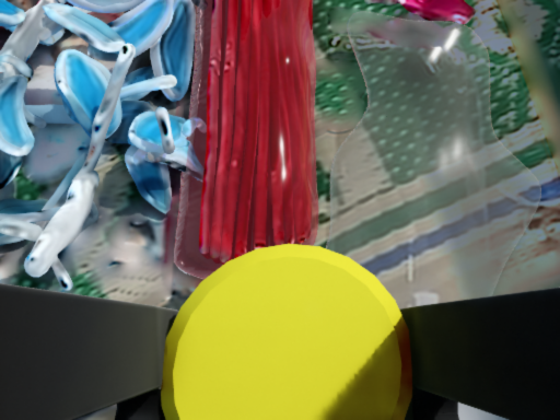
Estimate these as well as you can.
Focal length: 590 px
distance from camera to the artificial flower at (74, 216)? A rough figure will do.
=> About 0.32m.
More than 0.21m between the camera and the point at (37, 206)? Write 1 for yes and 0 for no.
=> 1
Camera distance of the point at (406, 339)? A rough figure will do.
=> I'd say 0.08m.
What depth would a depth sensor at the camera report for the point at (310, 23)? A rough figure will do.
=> It's about 0.39m away.
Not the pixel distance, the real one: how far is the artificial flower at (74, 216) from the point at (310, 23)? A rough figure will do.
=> Approximately 0.19m.
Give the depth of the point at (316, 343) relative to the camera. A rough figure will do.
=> I'd estimate 0.07m.
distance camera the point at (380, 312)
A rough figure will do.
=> About 0.07m from the camera.
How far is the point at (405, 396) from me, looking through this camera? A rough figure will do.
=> The camera is 0.07m from the point at (405, 396).
